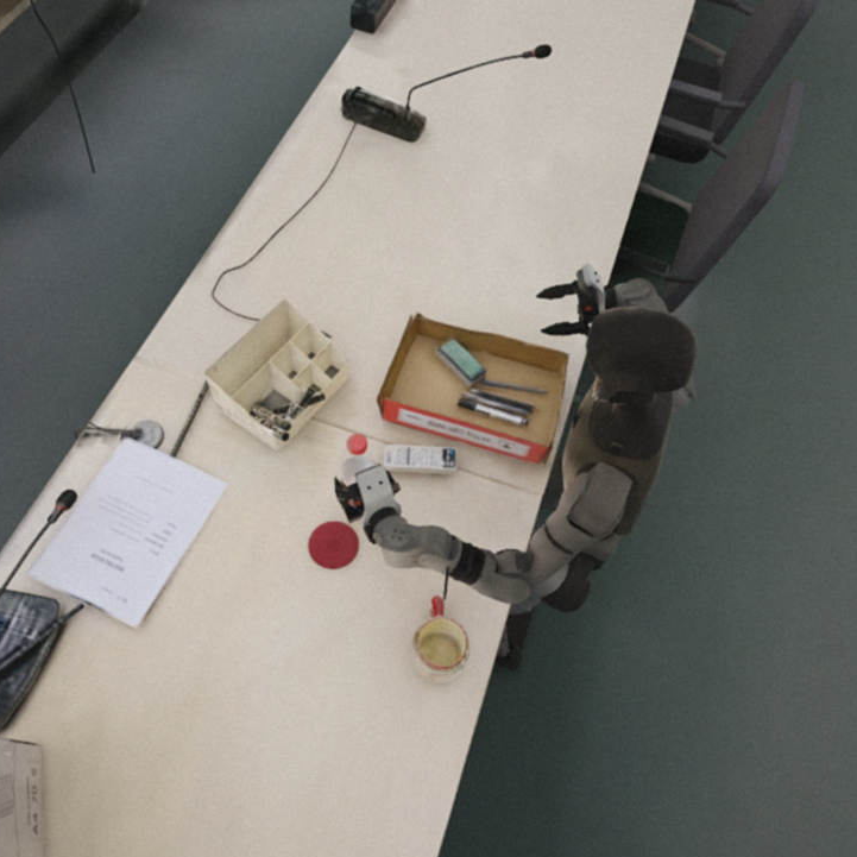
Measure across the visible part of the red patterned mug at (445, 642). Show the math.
Physical size ≈ 9.1 cm
Opposite edges: (417, 629), (469, 654)
Apparent size = √((469 − 417)² + (654 − 629)²) = 58 px
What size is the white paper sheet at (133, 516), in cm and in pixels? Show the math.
Physical size ≈ 29.0 cm
Opposite edges: (82, 602), (171, 456)
Apparent size = √((171 − 82)² + (602 − 456)²) = 171 px
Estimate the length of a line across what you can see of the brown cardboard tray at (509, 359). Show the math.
Physical size ≈ 35.0 cm
Opposite edges: (390, 363), (560, 411)
Apparent size = √((560 − 390)² + (411 − 363)²) = 177 px
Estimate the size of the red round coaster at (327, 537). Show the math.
Physical size ≈ 9.0 cm
Opposite edges: (307, 544), (358, 544)
Apparent size = 358 − 307 = 51 px
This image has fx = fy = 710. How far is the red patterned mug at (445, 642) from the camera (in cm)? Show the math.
Distance = focal length × physical size ÷ apparent size = 710 × 9.1 ÷ 58 = 111.4 cm
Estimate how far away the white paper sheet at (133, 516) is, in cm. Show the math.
Distance = focal length × physical size ÷ apparent size = 710 × 29.0 ÷ 171 = 120.4 cm
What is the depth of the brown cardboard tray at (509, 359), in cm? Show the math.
Distance = focal length × physical size ÷ apparent size = 710 × 35.0 ÷ 177 = 140.4 cm
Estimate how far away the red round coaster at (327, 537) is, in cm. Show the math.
Distance = focal length × physical size ÷ apparent size = 710 × 9.0 ÷ 51 = 125.3 cm
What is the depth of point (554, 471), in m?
1.496
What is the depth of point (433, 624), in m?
1.147
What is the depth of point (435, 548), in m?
1.057
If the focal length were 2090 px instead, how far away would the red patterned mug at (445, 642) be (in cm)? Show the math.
Distance = focal length × physical size ÷ apparent size = 2090 × 9.1 ÷ 58 = 327.9 cm
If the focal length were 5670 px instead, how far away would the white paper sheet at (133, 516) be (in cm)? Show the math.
Distance = focal length × physical size ÷ apparent size = 5670 × 29.0 ÷ 171 = 961.6 cm
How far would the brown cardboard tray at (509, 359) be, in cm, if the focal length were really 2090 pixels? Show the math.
Distance = focal length × physical size ÷ apparent size = 2090 × 35.0 ÷ 177 = 413.3 cm
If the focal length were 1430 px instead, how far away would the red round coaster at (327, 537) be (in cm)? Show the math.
Distance = focal length × physical size ÷ apparent size = 1430 × 9.0 ÷ 51 = 252.4 cm
